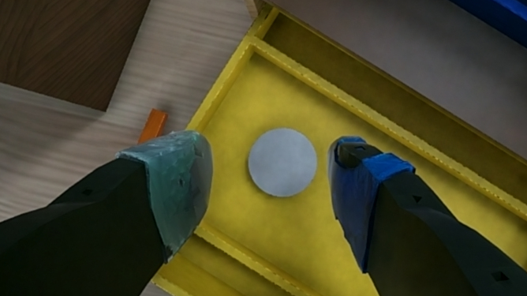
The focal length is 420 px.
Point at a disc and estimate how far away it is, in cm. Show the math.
Pixel: (277, 157)
Opposite edges: (282, 127), (282, 196)
Span in the image = 196 - 127 = 69 px
Actual span ≈ 2.4 cm
Distance = focal length · actual span / span in the image = 420 · 2.4 / 69 = 14.6 cm
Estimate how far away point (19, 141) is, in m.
0.234
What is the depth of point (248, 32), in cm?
14.2
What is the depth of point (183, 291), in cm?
12.4
